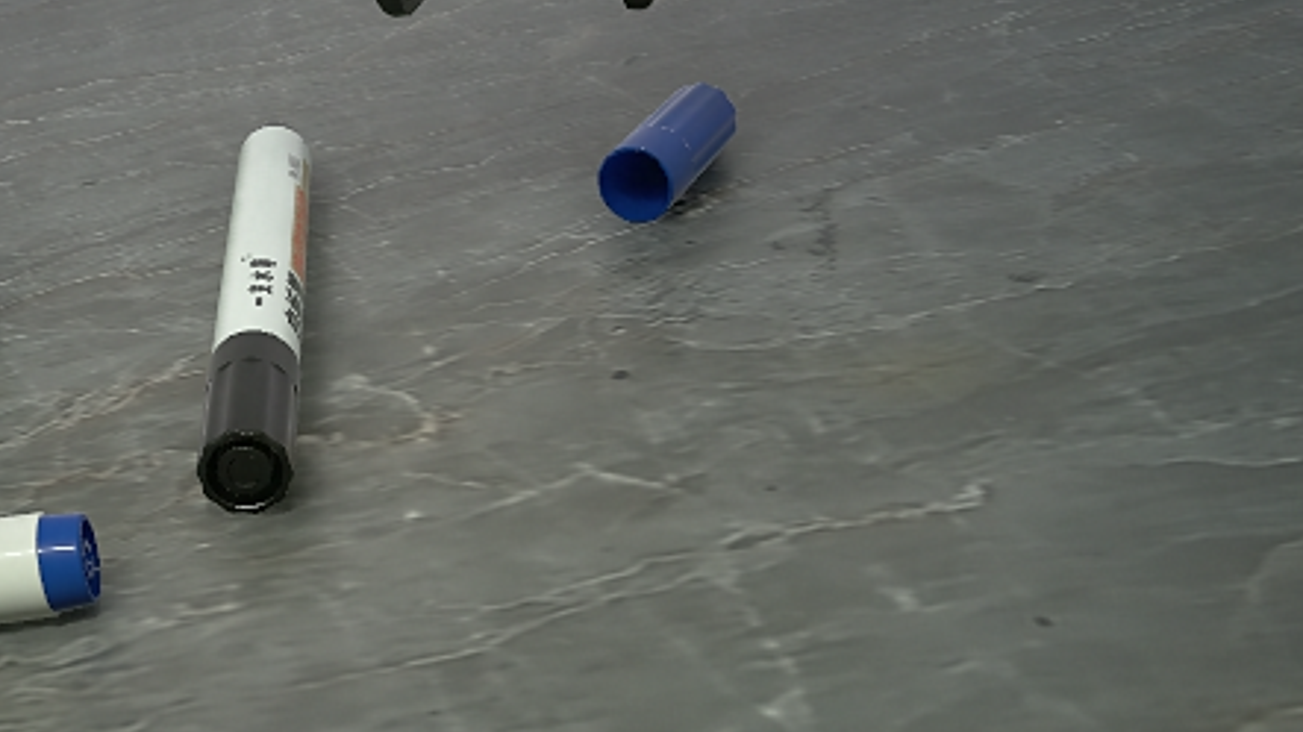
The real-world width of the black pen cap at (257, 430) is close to 0.5 in.
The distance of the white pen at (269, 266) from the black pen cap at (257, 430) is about 2.4 in.
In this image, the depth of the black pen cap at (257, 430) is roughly 11.3 in.
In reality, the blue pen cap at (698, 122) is 0.5 in wide.
